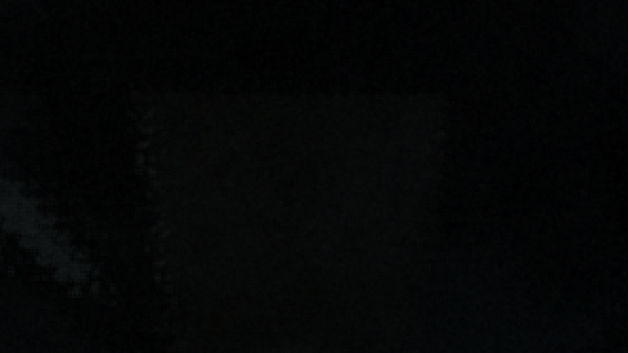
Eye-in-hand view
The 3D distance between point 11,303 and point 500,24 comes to 2.2 inches.
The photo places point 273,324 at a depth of 5.6 inches.
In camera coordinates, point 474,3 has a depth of 6.3 inches.
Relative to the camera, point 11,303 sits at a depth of 5.6 inches.
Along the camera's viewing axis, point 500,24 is 6.3 inches out.
